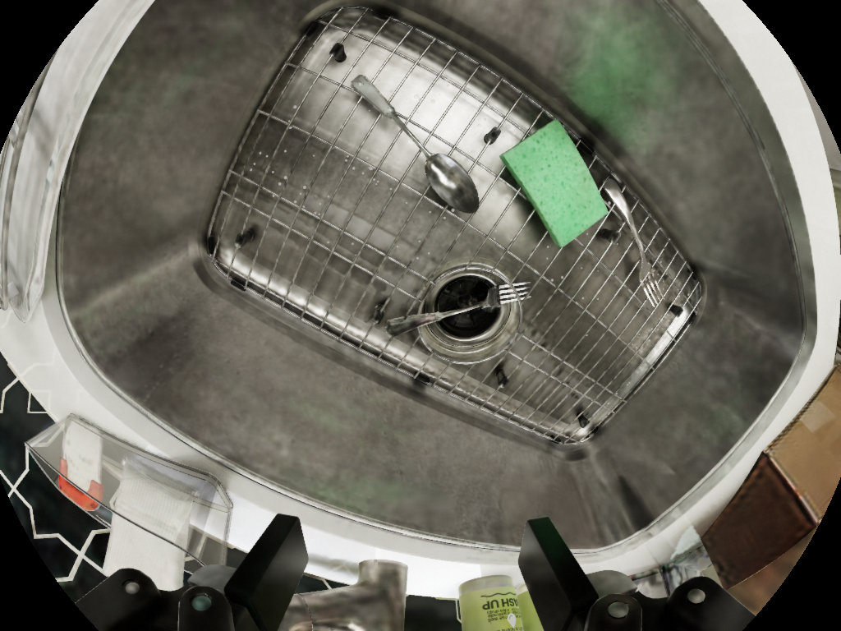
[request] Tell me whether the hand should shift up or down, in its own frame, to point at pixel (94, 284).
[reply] up
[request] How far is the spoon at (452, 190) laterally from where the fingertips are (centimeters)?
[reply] right 3.5cm
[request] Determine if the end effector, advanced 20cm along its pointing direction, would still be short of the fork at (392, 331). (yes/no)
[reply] yes
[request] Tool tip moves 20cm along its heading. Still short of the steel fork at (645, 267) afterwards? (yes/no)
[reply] yes
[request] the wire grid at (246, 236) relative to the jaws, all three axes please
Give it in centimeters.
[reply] left 19.9cm / up 15.8cm / forward 23.2cm
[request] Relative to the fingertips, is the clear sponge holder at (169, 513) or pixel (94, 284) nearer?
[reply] the clear sponge holder at (169, 513)
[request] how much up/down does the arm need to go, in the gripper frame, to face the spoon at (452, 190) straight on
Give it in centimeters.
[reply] up 19.3cm
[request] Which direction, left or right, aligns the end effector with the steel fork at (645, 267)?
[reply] right
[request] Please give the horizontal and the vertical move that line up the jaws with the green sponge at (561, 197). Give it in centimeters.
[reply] right 15.0cm / up 19.0cm
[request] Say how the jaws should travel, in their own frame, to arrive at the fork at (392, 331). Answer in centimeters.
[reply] left 2.9cm / up 4.8cm / forward 26.9cm
